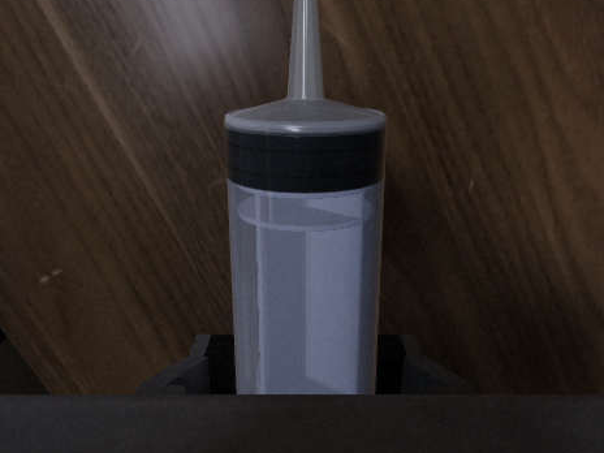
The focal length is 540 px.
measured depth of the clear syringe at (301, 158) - 138 millimetres
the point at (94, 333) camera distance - 275 millimetres
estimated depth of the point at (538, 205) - 253 millimetres
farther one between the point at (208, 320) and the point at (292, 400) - the point at (208, 320)
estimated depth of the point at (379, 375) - 176 millimetres
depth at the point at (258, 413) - 133 millimetres
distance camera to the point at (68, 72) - 231 millimetres
